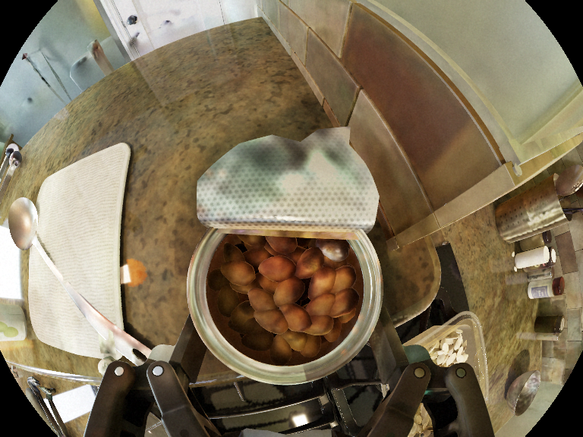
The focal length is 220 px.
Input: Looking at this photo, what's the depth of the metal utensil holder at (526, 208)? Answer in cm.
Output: 25.4cm from the camera.
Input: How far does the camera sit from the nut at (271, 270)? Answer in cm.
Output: About 9.8cm from the camera.
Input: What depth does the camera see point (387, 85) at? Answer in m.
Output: Somewhere near 0.095m.
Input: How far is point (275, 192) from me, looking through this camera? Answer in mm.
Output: That's 87mm.
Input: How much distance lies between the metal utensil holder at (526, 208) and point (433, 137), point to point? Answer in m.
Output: Just about 0.434m.
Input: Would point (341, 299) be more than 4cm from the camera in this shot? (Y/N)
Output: Y
